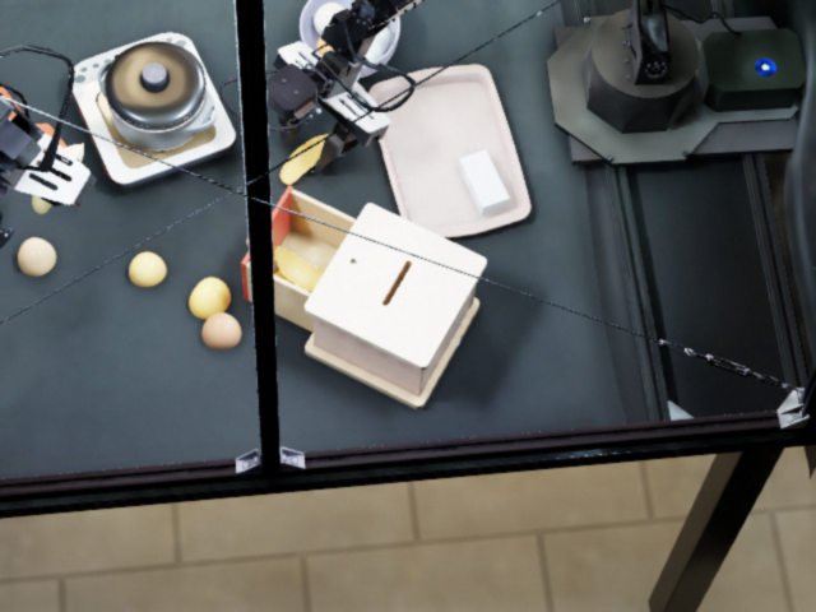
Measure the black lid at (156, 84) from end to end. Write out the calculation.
True size: about 11.4 cm
Endpoints: (104, 84), (206, 84)
Size in pixels = 206 - 104 = 102 px
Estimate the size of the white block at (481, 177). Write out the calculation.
True size: about 7.2 cm
Endpoints: (470, 154), (497, 210)
Size in pixels = sqrt((497 - 470)^2 + (210 - 154)^2) = 62 px
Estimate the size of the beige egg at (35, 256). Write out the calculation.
True size: about 4.2 cm
Endpoints: (22, 270), (49, 243)
Size in pixels = sqrt((49 - 22)^2 + (270 - 243)^2) = 38 px
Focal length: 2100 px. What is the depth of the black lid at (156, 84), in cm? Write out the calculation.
Distance from the camera = focal length * true size / size in pixels = 2100 * 11.4 / 102 = 234.7 cm
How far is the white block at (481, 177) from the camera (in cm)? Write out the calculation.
Distance from the camera = focal length * true size / size in pixels = 2100 * 7.2 / 62 = 243.9 cm
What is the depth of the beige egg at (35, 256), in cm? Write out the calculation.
Distance from the camera = focal length * true size / size in pixels = 2100 * 4.2 / 38 = 232.1 cm
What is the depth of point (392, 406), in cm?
231.4
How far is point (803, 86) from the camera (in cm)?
244.6
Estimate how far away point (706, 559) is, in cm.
271.9
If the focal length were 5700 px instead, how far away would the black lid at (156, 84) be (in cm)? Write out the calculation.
Distance from the camera = focal length * true size / size in pixels = 5700 * 11.4 / 102 = 637.1 cm
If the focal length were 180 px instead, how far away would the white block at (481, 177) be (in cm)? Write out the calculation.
Distance from the camera = focal length * true size / size in pixels = 180 * 7.2 / 62 = 20.9 cm
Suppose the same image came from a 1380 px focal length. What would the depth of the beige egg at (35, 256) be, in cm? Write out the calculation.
Distance from the camera = focal length * true size / size in pixels = 1380 * 4.2 / 38 = 152.5 cm
